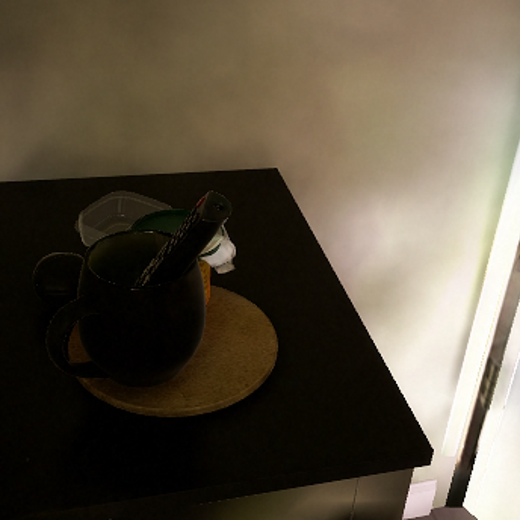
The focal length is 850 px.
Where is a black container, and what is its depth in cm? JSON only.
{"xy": [154, 348], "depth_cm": 66.3}
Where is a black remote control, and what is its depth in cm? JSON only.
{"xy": [174, 248], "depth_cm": 65.3}
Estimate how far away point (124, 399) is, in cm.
69.3
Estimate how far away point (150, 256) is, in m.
0.731
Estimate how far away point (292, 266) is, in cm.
90.1
